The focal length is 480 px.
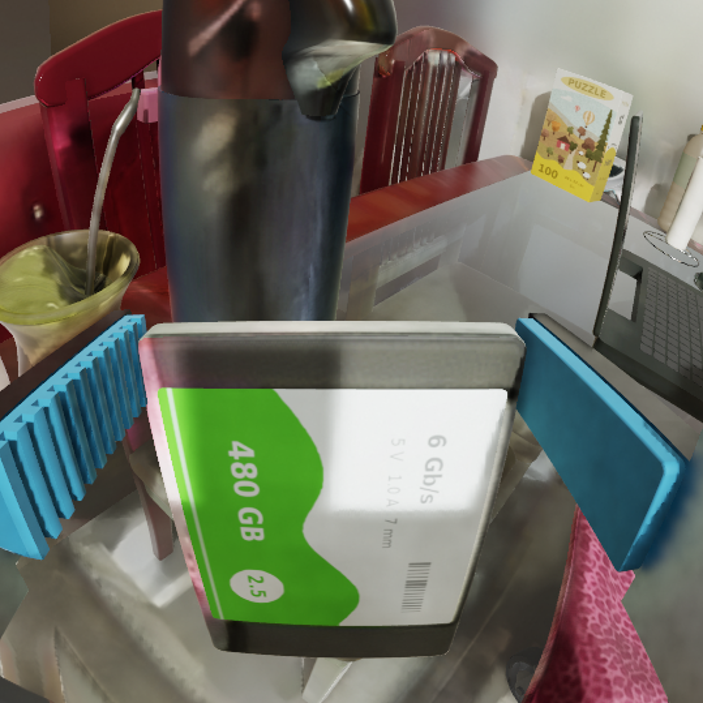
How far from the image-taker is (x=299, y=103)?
19.6 centimetres

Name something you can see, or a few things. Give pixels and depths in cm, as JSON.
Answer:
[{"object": "chair", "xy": [478, 104], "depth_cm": 94.7}, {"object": "puzzle box", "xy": [578, 125], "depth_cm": 88.4}, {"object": "black laptop", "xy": [673, 347], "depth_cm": 46.9}]

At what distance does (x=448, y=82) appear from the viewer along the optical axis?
2.821 feet

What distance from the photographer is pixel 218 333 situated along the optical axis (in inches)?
3.11

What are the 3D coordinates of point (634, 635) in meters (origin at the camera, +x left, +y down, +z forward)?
(-0.180, 0.172, 0.222)

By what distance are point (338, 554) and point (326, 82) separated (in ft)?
0.622

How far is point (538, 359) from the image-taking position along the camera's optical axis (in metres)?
0.075

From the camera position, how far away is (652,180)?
0.958 meters

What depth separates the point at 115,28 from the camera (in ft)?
1.192

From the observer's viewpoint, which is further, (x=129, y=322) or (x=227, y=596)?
(x=227, y=596)

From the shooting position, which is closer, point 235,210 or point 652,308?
point 235,210

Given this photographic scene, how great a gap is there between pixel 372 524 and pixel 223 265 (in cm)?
18.3

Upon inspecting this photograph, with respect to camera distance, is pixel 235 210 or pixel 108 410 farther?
pixel 235 210

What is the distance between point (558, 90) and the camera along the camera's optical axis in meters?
0.883

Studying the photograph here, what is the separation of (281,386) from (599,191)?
1.104 metres

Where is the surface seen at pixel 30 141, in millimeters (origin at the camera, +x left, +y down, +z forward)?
(453, -312, 529)

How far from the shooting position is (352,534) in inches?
3.78

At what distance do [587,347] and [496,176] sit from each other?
3.242 feet
